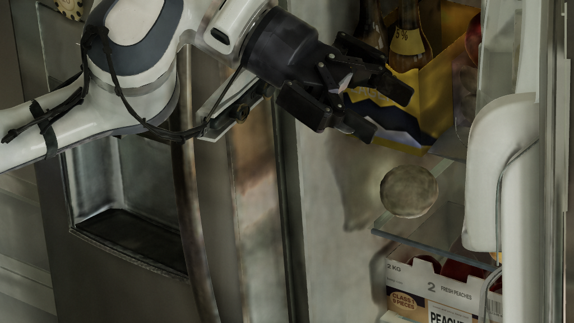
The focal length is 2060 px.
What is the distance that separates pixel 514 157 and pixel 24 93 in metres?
1.177

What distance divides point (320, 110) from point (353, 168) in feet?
2.813

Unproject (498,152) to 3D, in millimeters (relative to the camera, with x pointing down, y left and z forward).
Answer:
(-9, -200, 1953)

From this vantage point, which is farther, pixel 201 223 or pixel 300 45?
pixel 201 223

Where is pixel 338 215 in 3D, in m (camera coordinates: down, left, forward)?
(0.076, -0.073, 2.905)

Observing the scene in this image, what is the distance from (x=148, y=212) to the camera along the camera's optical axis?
3000 mm

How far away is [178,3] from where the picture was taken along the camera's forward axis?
2.099 metres

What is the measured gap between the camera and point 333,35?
2.766 metres

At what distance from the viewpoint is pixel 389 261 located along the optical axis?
304.7 cm

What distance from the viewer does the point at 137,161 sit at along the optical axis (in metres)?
2.967

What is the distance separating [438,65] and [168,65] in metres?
0.737

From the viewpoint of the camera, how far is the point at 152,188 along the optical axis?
116.86 inches

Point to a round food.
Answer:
[416, 195]

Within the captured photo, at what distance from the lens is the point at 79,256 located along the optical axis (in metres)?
3.034

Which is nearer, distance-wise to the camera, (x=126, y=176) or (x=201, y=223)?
(x=201, y=223)

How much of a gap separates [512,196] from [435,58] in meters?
0.817

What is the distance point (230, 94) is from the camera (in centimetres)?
214.2

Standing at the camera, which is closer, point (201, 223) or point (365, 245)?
point (201, 223)
